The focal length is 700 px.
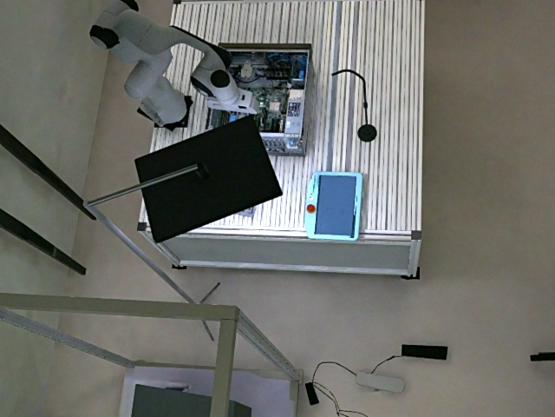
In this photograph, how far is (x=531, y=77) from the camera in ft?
12.26

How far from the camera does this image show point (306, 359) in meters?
3.40

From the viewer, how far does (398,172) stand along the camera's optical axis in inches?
116.13

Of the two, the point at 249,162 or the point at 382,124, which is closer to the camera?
the point at 249,162

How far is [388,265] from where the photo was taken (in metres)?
3.28

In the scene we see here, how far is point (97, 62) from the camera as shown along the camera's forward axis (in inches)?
159.28

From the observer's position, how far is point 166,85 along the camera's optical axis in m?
2.95

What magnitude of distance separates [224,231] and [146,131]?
125.5cm

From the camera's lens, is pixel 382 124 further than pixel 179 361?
No

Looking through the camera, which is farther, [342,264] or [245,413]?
[342,264]

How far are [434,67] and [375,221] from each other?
52.89 inches

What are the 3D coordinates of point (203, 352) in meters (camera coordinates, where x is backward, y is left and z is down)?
(-3.488, 0.371, 0.719)

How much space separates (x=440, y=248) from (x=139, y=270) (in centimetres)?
156.9

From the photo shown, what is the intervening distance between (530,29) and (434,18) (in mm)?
520

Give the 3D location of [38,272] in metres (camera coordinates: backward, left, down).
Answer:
(-3.434, 1.178, 0.314)

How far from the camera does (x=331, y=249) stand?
311.6 cm

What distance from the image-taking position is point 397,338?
3372 millimetres
